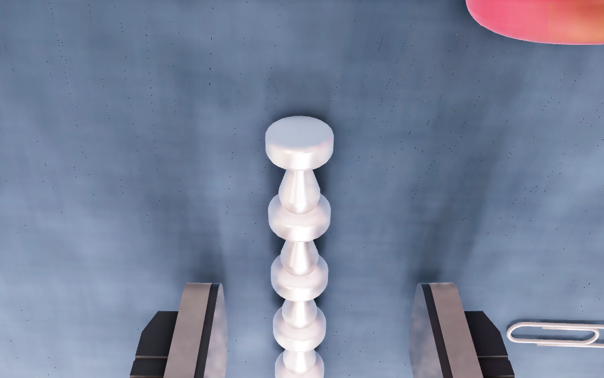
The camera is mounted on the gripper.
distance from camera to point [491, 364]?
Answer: Roughly 107 mm
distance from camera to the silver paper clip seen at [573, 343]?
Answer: Roughly 143 mm
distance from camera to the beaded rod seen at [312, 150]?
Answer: Roughly 97 mm
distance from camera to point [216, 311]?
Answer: Roughly 113 mm
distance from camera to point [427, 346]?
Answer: Roughly 111 mm
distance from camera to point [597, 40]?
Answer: Roughly 61 mm
